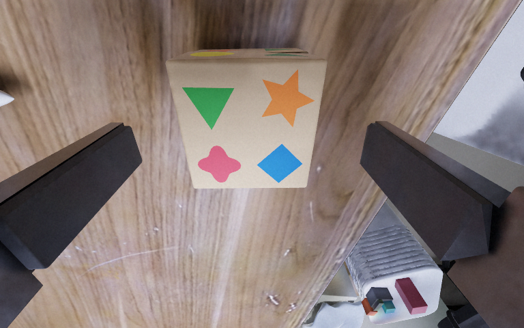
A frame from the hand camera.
Q1. Tell me the horizontal and vertical moves to align the end effector with the spot at (482, 61). In mm, please. Count left and up as positive.
A1. [-320, 2]

Q2. Would you say the spot at (148, 190) is less than 140 mm from the gripper's fingertips?
A2. Yes.

Q3. How far are the tips of the gripper jaws from the spot at (4, 119), in mm?
A3. 152

Q4. how far do the fingers have to go forward to get to the spot at (482, 61)
In mm, please.
A4. 248

